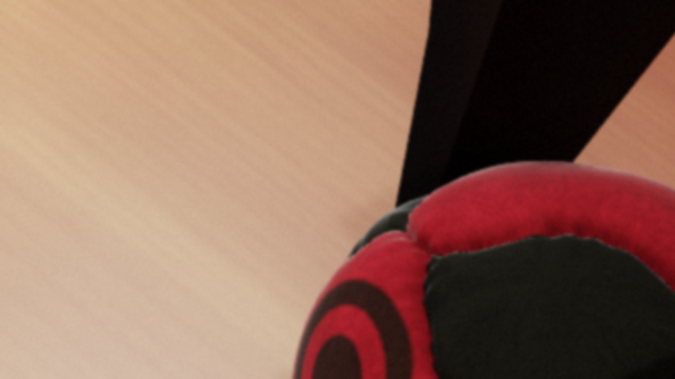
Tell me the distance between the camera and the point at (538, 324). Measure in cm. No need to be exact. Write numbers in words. thirty-seven centimetres
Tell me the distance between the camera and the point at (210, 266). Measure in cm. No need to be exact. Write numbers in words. fifty centimetres
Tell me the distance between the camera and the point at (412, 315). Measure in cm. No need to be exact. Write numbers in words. thirty-eight centimetres
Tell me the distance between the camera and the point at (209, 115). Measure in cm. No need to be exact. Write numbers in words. fifty-two centimetres
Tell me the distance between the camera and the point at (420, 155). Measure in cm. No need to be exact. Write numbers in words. forty-one centimetres
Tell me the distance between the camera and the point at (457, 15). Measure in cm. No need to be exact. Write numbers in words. forty centimetres
